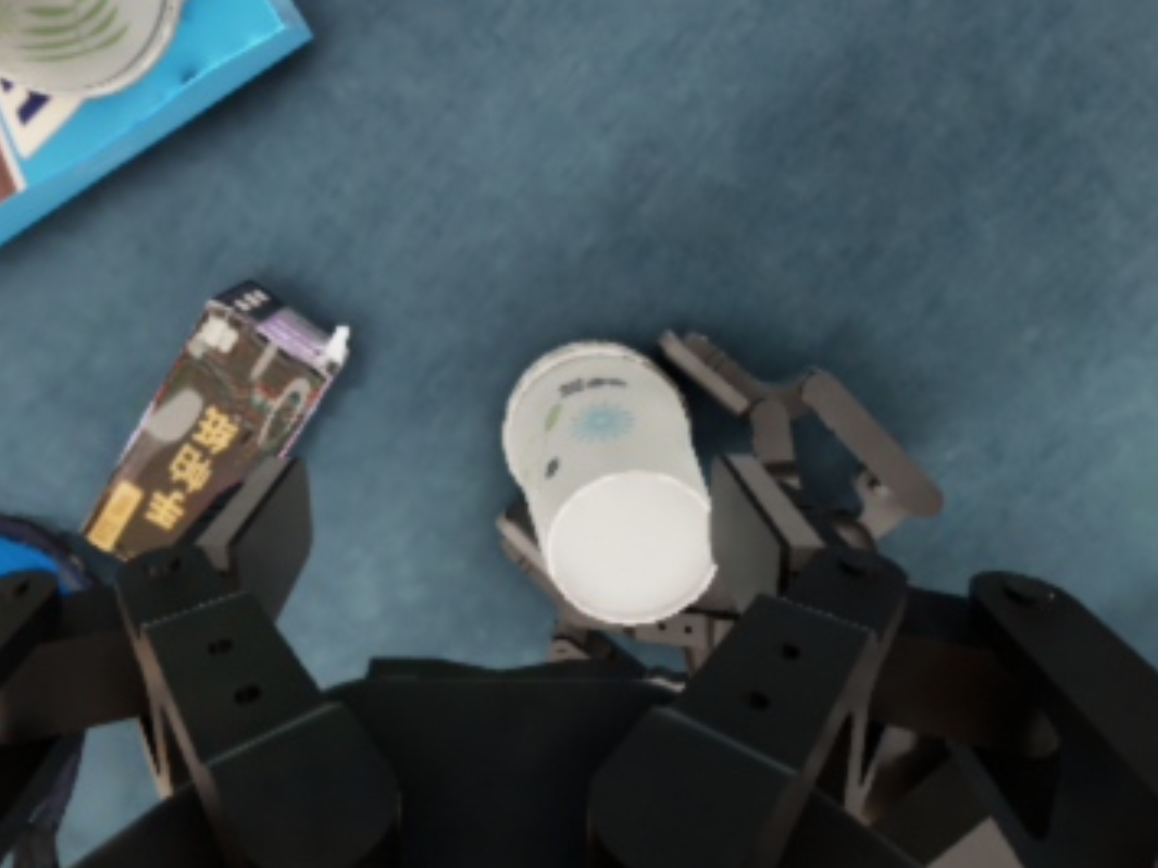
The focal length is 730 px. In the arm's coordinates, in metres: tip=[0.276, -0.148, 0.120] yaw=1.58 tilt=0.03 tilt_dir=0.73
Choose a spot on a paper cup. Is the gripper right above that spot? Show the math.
Paper cup: at (579, 403)
Where the gripper would land: (504, 327)
Error right in the picture: about 0.024 m
Error up in the picture: about -0.013 m
Picture right, in the arm's axes = (cos(yaw), sin(yaw)) = (cos(1.58), sin(1.58)) = (-0.009, 1.000)
Picture up, in the arm's axes = (-sin(yaw), cos(yaw)) = (-1.000, -0.009)
Move = error right * picture right + error up * picture up = 0.024 * (-0.009, 1.000) + (-0.013) * (-1.000, -0.009) = (0.013, 0.024) m
Target = tip + move = (0.276, -0.148) + (0.013, 0.024) = (0.289, -0.124) m
Distance to move = sqrt(0.013^2 + 0.024^2) = 0.027 m
Lined up (within 0.02 m)? 0.027 >= 0.02, so no
